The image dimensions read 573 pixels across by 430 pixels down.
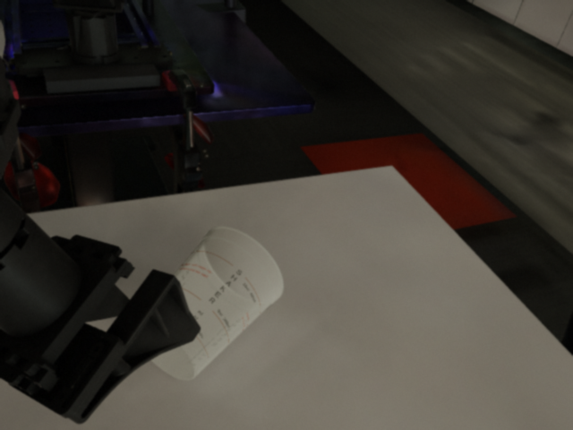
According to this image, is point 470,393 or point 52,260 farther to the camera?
point 470,393

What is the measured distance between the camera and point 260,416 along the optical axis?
438mm

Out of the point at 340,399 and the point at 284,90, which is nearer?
the point at 340,399

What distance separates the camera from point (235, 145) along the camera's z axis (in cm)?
214.8

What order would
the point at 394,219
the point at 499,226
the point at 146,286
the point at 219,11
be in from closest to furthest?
the point at 146,286 → the point at 394,219 → the point at 219,11 → the point at 499,226

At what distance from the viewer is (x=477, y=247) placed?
182.9 centimetres

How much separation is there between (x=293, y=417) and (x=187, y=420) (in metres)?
0.086

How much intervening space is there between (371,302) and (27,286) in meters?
0.350

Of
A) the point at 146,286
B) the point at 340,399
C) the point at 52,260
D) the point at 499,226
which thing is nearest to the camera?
the point at 52,260

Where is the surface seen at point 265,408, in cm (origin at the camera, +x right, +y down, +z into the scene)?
(-1.8, 16.0, 44.4)

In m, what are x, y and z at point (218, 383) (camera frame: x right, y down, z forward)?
(-0.058, 0.144, 0.456)

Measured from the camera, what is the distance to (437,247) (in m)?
0.639

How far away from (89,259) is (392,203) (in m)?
0.445

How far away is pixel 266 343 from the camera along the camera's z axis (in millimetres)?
496

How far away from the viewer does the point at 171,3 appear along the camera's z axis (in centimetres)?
104.7

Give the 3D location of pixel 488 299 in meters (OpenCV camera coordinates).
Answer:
(0.219, 0.092, 0.580)

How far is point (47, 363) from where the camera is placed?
304mm

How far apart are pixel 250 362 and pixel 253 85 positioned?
46.2cm

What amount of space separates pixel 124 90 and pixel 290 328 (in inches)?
15.46

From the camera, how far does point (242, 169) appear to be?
201.9cm

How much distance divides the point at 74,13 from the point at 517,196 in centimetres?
187.5

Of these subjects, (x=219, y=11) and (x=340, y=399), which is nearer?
(x=340, y=399)

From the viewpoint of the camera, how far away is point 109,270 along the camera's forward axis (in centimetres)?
33.1
